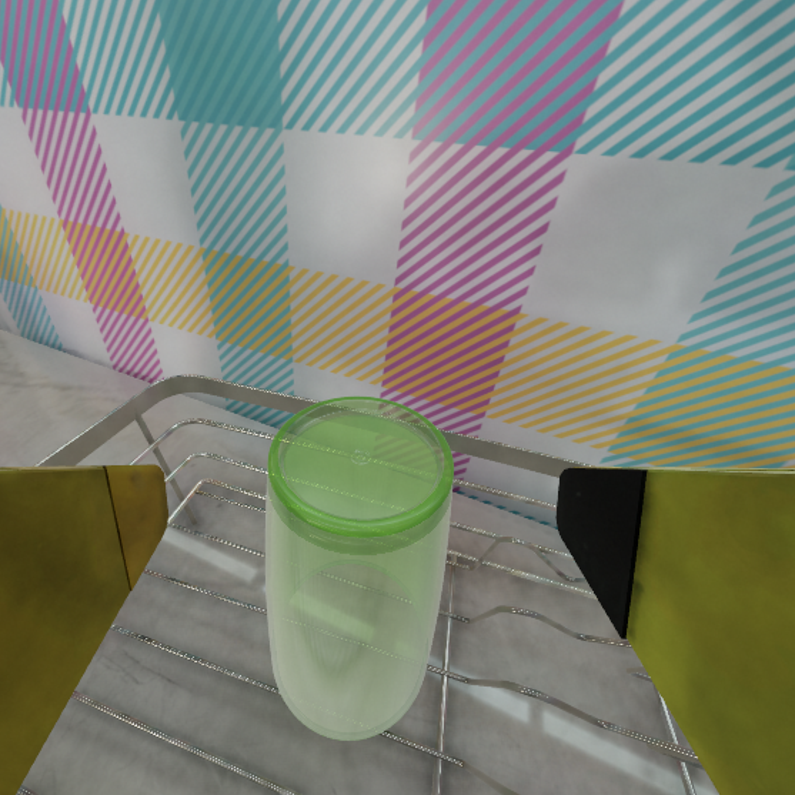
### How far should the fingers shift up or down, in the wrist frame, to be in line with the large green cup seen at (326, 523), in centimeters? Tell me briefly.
About 1.5 cm down.

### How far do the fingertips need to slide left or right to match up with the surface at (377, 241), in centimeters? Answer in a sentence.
It's 1.1 cm to the right.

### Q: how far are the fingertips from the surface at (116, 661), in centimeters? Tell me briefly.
approx 23.0 cm

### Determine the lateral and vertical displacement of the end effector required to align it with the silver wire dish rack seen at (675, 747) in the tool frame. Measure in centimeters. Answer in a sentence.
Go 10.8 cm to the right and 10.8 cm down.

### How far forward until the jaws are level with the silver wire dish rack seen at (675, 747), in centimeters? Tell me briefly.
3.1 cm along the approach axis.

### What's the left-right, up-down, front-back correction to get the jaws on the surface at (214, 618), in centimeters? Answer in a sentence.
Go 9.2 cm to the left, 14.5 cm down and 12.5 cm forward.

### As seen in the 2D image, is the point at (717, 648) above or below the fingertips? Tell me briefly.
In the 2D image, the point at (717, 648) is below the fingertips.

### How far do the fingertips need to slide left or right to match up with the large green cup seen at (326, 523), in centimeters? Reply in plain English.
For the large green cup seen at (326, 523): 1.0 cm to the left.

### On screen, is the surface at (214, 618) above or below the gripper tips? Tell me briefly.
The surface at (214, 618) appears below the gripper tips in the photo.

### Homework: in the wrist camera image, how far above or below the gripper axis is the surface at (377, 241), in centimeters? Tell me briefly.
9.2 cm up in the wrist view.

